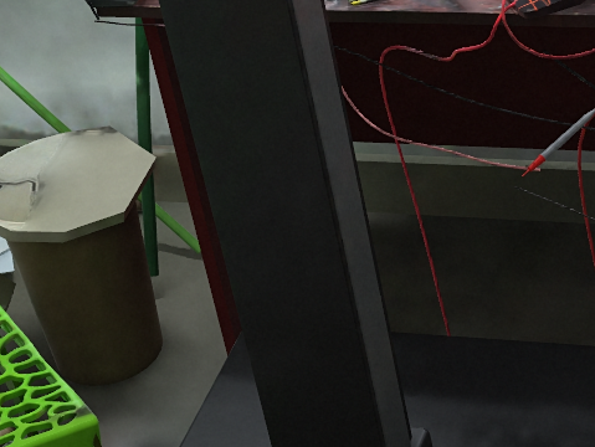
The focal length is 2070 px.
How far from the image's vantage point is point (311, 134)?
2.156m

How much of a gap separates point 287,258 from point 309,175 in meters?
0.124

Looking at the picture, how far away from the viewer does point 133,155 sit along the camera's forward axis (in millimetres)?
3231

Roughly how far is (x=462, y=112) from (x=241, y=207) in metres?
1.157

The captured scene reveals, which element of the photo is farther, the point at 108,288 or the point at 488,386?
the point at 108,288

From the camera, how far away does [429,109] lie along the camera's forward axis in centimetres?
336.5

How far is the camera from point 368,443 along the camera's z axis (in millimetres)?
2407

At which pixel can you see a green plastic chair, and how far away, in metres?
(83, 426), 2.540 metres

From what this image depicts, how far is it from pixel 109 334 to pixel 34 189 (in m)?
0.265

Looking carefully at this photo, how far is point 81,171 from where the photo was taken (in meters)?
3.219

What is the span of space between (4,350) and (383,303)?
74.0cm

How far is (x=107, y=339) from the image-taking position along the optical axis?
327.9 cm

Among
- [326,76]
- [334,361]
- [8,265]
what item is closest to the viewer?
[326,76]

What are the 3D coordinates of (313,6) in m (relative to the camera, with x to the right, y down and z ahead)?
(0.017, -0.223, 2.122)

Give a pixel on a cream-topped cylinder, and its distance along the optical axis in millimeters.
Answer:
[60,211], 3138 millimeters

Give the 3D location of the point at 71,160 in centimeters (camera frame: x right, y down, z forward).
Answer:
(-35.6, -9.9, 325.1)

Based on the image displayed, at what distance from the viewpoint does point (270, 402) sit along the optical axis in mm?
2418

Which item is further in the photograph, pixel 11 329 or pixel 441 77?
pixel 441 77

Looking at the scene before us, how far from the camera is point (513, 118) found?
332.0 cm
